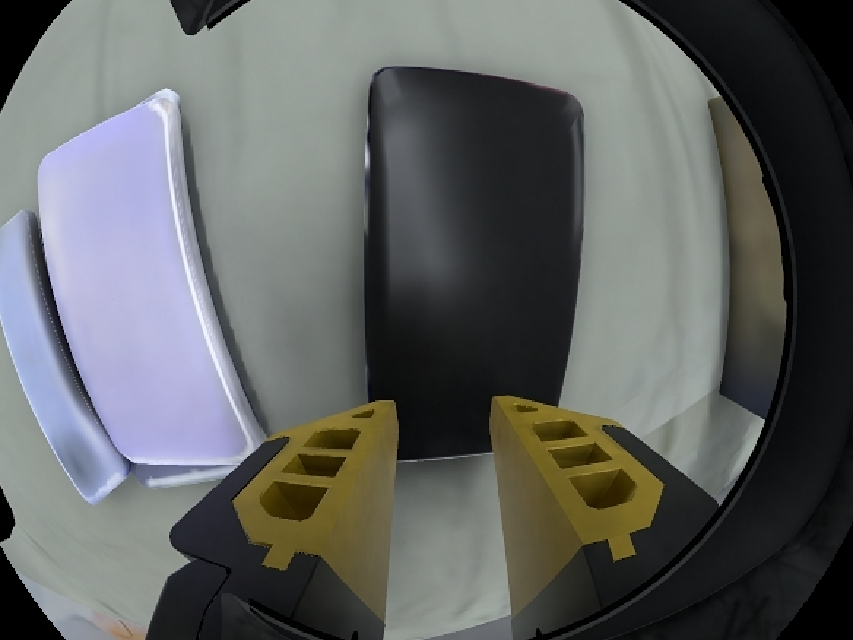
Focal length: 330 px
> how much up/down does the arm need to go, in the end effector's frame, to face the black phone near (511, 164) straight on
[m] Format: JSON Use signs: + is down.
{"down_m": -0.07}
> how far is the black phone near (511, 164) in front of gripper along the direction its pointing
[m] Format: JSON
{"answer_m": 0.06}
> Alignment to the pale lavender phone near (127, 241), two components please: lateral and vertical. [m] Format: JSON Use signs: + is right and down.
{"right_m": -0.12, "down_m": -0.06}
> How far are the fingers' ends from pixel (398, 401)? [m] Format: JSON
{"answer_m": 0.04}
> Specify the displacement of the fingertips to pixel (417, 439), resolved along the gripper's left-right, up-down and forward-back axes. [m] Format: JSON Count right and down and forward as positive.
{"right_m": -0.01, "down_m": 0.04, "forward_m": 0.02}
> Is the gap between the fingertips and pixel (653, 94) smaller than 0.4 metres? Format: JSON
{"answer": true}
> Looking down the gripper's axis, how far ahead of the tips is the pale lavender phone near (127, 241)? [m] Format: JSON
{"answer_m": 0.02}
